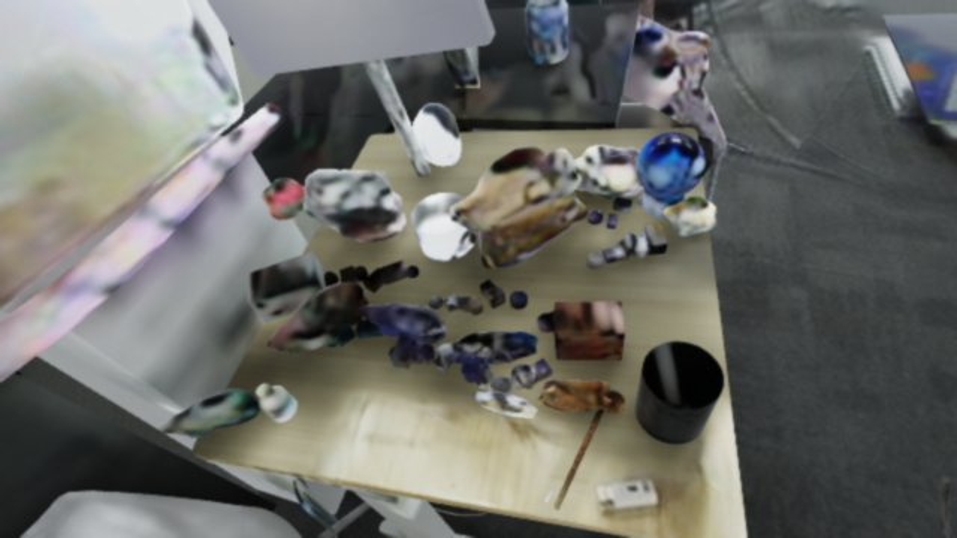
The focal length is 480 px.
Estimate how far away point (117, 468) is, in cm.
72.4
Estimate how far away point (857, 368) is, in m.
1.338
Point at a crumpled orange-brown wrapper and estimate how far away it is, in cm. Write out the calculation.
Location: (576, 401)
Edge pixels: (541, 396), (605, 396)
Size in pixels = 605 - 541 = 64 px
True size ≈ 7.4 cm
Distance = focal length * true size / size in pixels = 480 * 7.4 / 64 = 55.5 cm
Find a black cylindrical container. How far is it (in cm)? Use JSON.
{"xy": [696, 386], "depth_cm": 47.3}
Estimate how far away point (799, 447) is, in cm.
123.4
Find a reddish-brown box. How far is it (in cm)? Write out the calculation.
Location: (588, 322)
Edge pixels: (553, 331), (624, 331)
Size in pixels = 624 - 553 = 71 px
True size ≈ 8.2 cm
Distance = focal length * true size / size in pixels = 480 * 8.2 / 71 = 55.4 cm
